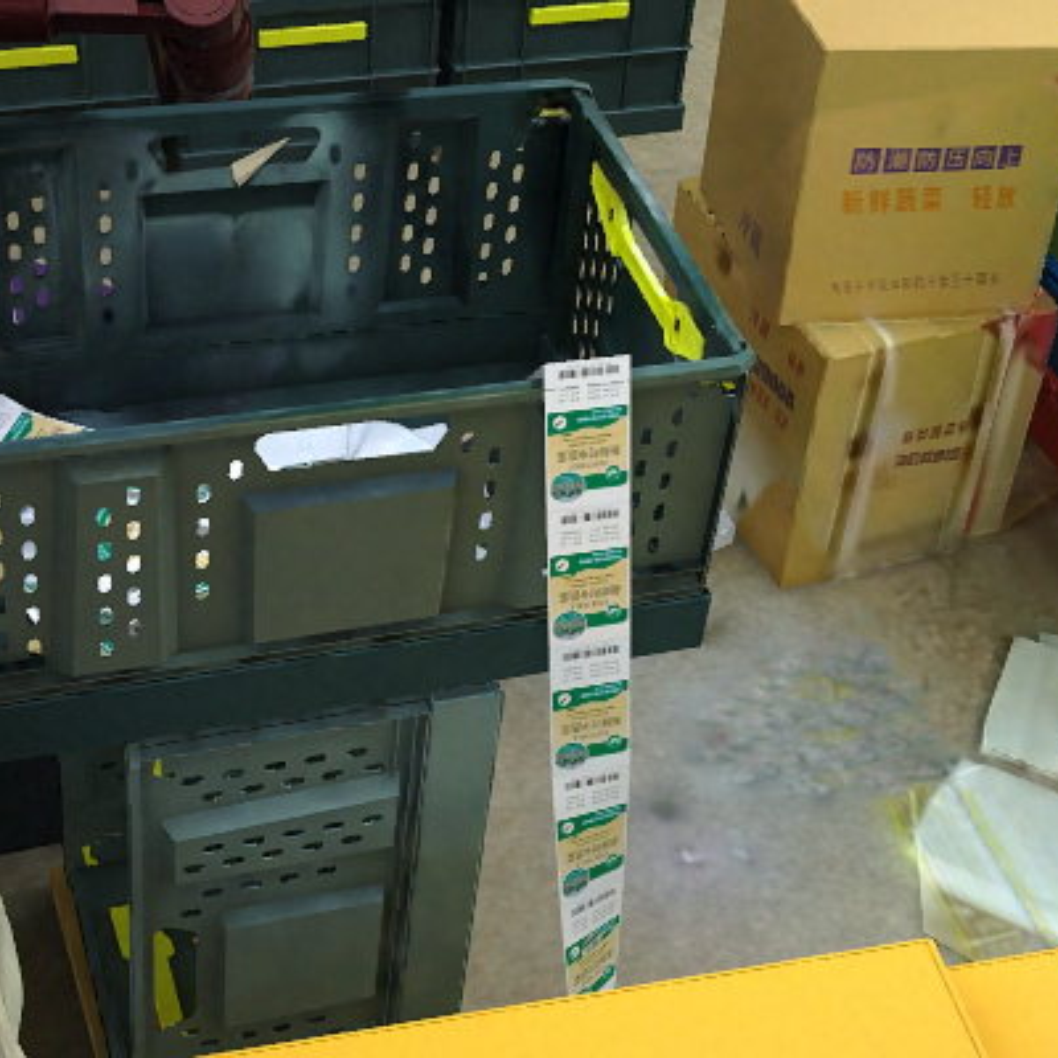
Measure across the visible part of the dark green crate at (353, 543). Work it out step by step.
Physical size ≈ 48.9 cm
Opposite edges: (264, 98), (362, 703)
Size in pixels = sqrt((362 - 264)^2 + (703 - 98)^2) = 613 px
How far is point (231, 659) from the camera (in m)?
1.640
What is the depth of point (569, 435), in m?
1.585
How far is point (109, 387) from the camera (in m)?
1.908
